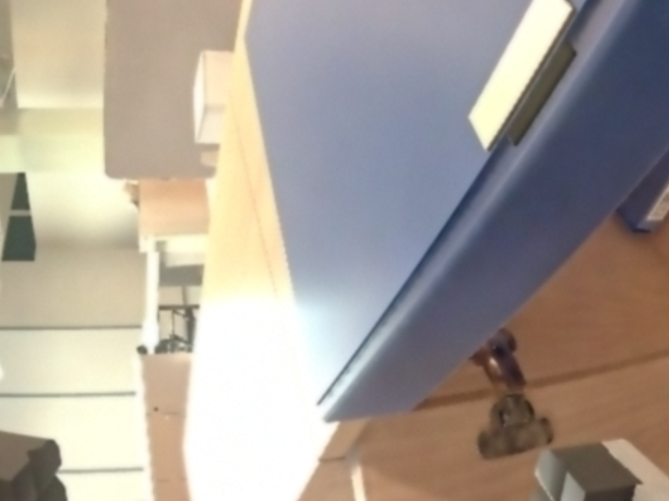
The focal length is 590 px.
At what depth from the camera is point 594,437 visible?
0.392m

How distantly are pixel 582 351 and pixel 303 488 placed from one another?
237 millimetres

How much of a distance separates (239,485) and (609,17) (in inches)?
24.62

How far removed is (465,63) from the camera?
11.8 centimetres

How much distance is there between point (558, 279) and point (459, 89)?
0.409 meters

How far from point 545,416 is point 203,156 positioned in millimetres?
1270

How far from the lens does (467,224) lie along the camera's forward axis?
0.123m

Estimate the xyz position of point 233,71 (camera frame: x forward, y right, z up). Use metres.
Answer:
(0.579, -0.103, 0.183)

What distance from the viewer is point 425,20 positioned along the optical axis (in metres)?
0.132

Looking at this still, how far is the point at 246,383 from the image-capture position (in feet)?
1.788

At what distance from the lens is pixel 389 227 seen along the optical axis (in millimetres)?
156

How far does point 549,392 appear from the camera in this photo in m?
0.395

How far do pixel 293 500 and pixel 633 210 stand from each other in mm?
425

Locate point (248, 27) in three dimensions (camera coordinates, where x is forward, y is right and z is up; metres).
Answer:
(0.325, -0.050, 0.130)

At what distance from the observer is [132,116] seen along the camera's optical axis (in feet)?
4.464

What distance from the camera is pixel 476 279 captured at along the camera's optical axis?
13.9cm

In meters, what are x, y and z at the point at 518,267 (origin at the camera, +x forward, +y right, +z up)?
(0.139, 0.045, -0.005)
